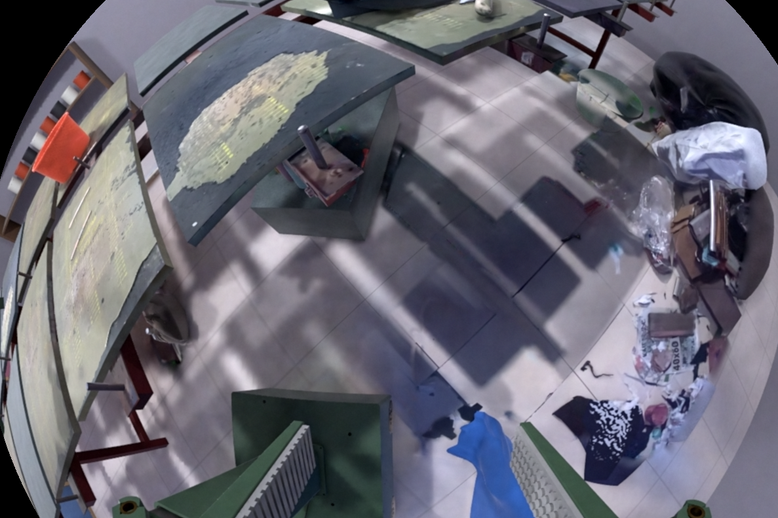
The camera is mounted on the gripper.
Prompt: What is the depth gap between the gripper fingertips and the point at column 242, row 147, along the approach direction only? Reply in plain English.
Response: Moving straight along its axis, the tool tip reaches the level of the point at column 242, row 147 after 23.6 cm.

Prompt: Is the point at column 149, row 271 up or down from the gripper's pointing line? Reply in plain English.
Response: For pointing at the point at column 149, row 271, the required vertical shift in the gripper frame is up.

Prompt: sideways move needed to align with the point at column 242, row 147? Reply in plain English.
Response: The left/right gap between the gripper fingers and the point at column 242, row 147 measures 24.7 cm to the left.

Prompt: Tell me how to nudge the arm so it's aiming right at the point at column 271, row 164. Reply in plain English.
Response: To face the point at column 271, row 164 head-on, the hand should translate 19.1 cm to the left and 22.8 cm up.

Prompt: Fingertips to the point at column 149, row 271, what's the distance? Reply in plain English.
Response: The distance from the fingertips to the point at column 149, row 271 is 44.2 cm.

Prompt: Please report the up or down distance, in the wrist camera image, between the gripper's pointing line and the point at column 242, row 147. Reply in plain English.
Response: The up/down offset of the point at column 242, row 147 from the tool axis, in the end effector's frame, is 26.5 cm up.

